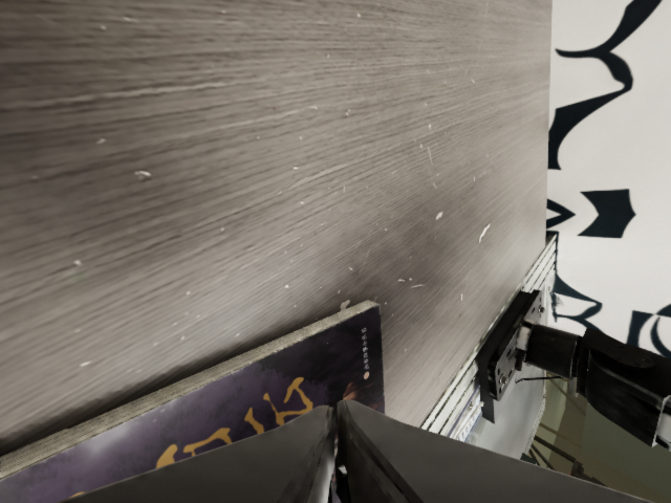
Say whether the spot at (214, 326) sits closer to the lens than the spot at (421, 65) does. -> yep
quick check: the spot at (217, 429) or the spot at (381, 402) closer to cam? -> the spot at (217, 429)
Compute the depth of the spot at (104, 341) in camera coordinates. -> 9.3 cm
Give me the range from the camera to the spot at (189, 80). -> 9.9 cm
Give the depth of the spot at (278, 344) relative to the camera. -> 13.3 cm
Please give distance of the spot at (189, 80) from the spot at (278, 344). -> 13.4 cm
